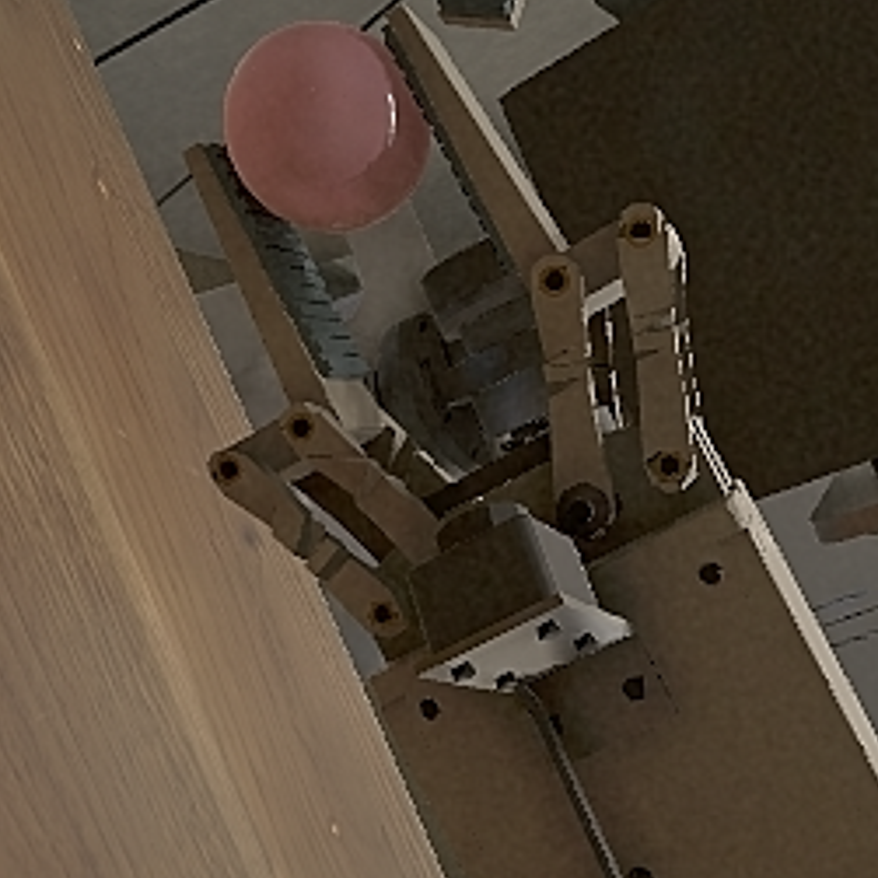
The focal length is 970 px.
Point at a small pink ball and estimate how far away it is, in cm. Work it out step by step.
Pixel: (292, 127)
Endpoints: (234, 172), (405, 87)
Span in pixels = √((405 - 234)² + (172 - 87)²) = 191 px
Actual span ≈ 3.8 cm
Distance = focal length · actual span / span in pixels = 970 · 3.8 / 191 = 19.3 cm
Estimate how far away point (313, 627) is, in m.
0.421
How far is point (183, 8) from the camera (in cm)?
130.2
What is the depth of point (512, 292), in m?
0.651
